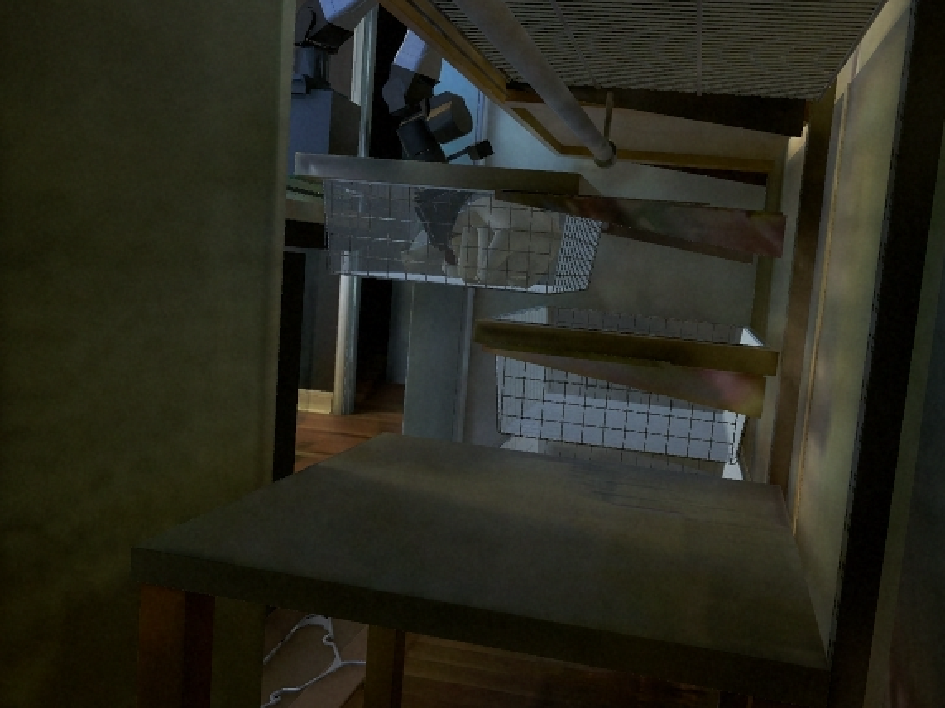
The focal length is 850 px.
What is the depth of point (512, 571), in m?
0.74
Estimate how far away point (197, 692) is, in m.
0.75
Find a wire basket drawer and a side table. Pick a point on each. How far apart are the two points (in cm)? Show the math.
Wire basket drawer: at (396, 200), depth ≈ 131.9 cm
Side table: at (707, 586), depth ≈ 74.7 cm
Offset across the image ≈ 57.2 cm
Depth offset = 131.9 - 74.7 = 57.2 cm
Total distance = √(offset across the image² + depth offset²) = √(57.2² + 57.2²) = 80.9 cm
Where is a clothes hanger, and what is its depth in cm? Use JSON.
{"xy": [331, 669], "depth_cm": 152.9}
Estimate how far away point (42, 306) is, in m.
0.67
